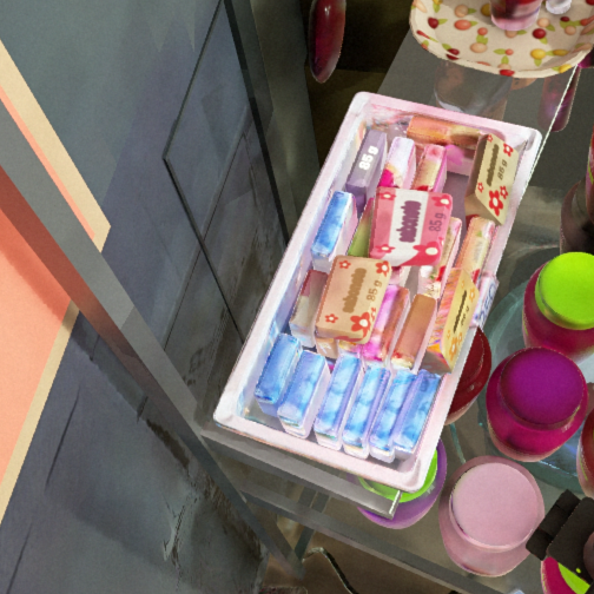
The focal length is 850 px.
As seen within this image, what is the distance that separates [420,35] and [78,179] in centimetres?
50.1

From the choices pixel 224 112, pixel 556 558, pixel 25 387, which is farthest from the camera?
pixel 224 112

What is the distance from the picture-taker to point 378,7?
152.1cm

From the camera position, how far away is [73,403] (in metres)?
0.73

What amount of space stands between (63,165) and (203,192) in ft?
1.12

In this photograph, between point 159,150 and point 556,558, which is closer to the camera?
point 556,558

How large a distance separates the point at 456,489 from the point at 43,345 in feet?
1.46

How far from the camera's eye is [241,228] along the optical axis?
1157mm

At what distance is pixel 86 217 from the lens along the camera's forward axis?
0.70m

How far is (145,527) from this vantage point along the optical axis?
96.1 centimetres

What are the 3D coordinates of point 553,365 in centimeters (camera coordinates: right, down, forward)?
(27.5, 7.4, 91.0)

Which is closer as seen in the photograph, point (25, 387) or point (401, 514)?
point (25, 387)

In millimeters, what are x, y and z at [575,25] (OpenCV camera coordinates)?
(326, -318, 1007)

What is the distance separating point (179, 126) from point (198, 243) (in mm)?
160

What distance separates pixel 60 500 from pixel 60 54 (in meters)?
0.38

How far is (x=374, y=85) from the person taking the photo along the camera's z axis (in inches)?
66.53

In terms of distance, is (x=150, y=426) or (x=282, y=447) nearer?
(x=282, y=447)

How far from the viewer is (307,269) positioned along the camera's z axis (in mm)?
906

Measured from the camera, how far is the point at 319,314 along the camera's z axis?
0.80 m

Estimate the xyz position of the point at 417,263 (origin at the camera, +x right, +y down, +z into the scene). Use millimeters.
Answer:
(116, -32, 820)

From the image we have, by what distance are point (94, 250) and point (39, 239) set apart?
4.3 centimetres

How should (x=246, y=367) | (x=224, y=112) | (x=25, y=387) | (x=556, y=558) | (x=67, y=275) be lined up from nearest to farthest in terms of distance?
(x=67, y=275), (x=25, y=387), (x=556, y=558), (x=246, y=367), (x=224, y=112)

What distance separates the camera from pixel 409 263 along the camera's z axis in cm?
82.1
